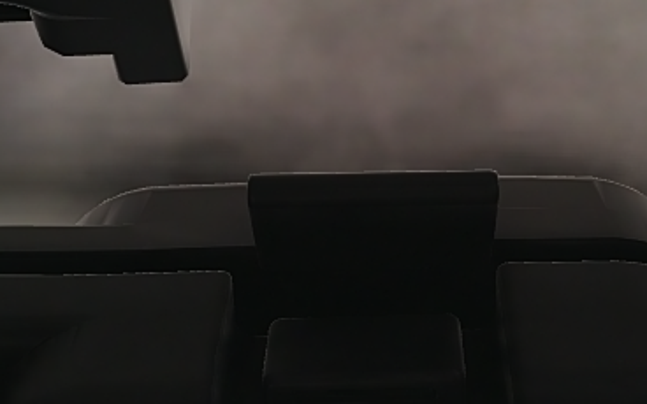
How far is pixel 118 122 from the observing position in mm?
206

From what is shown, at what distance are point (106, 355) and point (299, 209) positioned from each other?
0.03 meters

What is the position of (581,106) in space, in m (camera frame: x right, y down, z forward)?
(0.034, -0.013, 0.203)

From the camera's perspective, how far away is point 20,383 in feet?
0.55

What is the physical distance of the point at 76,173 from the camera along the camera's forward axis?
0.686 ft

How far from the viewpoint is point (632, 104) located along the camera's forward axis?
0.20 m

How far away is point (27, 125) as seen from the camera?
0.21 meters

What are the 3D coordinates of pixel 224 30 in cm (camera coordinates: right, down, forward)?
(-1.3, -2.2, 19.9)

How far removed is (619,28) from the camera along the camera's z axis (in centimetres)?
19.8

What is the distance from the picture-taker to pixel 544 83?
0.20 meters

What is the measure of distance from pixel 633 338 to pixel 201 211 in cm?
5.8

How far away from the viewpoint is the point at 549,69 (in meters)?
0.20

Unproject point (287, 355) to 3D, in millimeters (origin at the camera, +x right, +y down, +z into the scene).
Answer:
(-4, 17, 167)

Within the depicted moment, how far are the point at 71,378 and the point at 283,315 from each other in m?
0.03

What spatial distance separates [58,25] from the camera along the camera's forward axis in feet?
0.37
